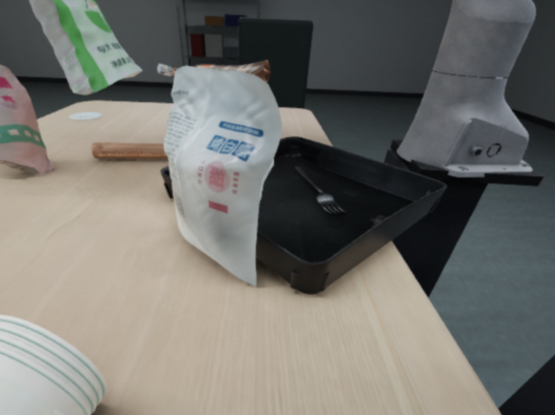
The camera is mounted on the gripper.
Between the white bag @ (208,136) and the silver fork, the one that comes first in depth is the white bag.
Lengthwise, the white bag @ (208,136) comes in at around 0.159 meters.
